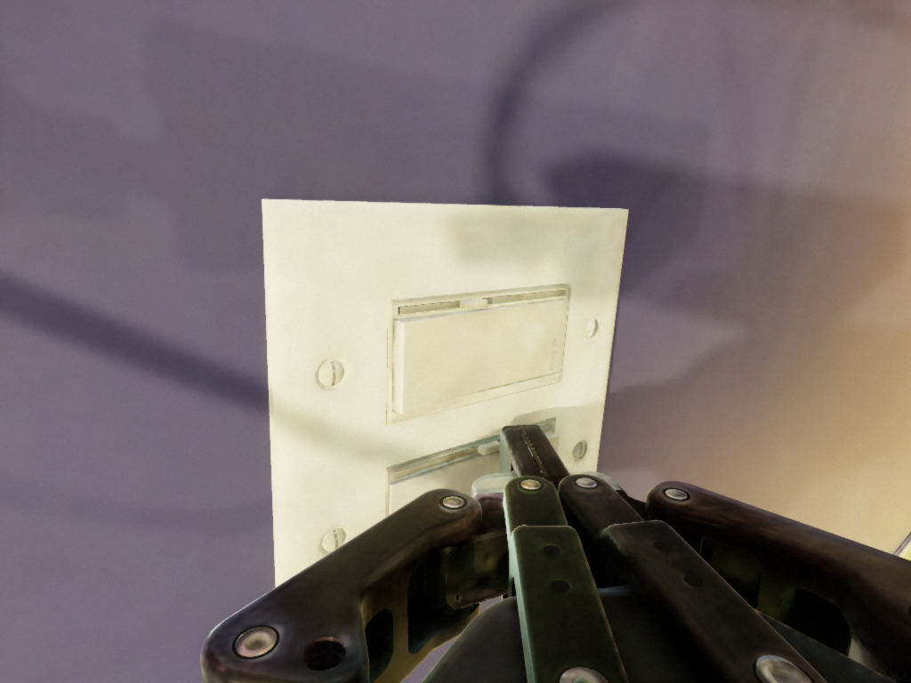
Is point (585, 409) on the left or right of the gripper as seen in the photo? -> Right.
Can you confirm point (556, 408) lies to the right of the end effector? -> Yes.
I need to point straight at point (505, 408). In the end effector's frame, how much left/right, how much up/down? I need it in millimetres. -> Left by 3 mm, up by 13 mm.
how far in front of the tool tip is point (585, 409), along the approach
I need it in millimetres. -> 29 mm.
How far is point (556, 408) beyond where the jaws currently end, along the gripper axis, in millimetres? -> 20 mm.
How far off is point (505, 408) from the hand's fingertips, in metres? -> 0.015 m.
